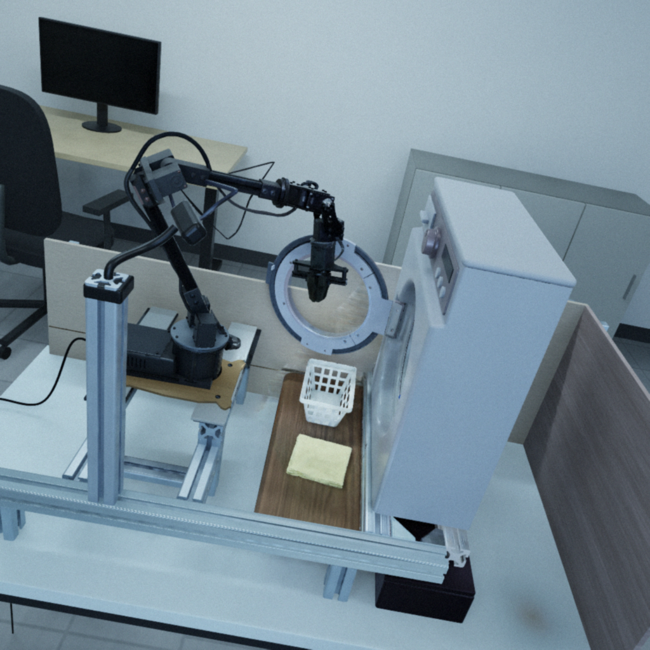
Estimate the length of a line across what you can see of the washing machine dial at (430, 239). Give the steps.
Physical size ≈ 3.9 cm
Edges: (428, 255), (433, 229)
Apparent size = √((433 - 428)² + (255 - 229)²) = 26 px
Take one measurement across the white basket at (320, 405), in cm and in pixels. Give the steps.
Physical size ≈ 10.3 cm
Edges: (301, 388), (353, 398)
Apparent size = √((353 - 301)² + (398 - 388)²) = 53 px
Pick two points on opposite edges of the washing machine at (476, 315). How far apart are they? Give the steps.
Physical size ≈ 55.7 cm
Edges: (419, 521), (512, 191)
Apparent size = √((512 - 419)² + (521 - 191)²) = 343 px
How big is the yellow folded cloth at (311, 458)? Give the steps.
Physical size ≈ 10.1 cm
Edges: (292, 453), (346, 468)
Apparent size = √((346 - 292)² + (468 - 453)²) = 56 px
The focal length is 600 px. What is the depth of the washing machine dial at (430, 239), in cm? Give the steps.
Distance = focal length · physical size / apparent size = 600 · 3.9 / 26 = 90.0 cm
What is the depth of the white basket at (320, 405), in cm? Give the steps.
Distance = focal length · physical size / apparent size = 600 · 10.3 / 53 = 116.6 cm
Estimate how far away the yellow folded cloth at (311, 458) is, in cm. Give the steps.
Distance = focal length · physical size / apparent size = 600 · 10.1 / 56 = 108.2 cm
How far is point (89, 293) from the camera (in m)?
0.708
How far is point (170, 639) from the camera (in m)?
1.648
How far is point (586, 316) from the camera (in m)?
1.187
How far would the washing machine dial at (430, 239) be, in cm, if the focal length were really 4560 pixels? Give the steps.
Distance = focal length · physical size / apparent size = 4560 · 3.9 / 26 = 684.0 cm
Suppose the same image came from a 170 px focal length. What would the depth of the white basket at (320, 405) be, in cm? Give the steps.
Distance = focal length · physical size / apparent size = 170 · 10.3 / 53 = 33.0 cm
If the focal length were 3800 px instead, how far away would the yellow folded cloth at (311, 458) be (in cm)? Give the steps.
Distance = focal length · physical size / apparent size = 3800 · 10.1 / 56 = 685.4 cm
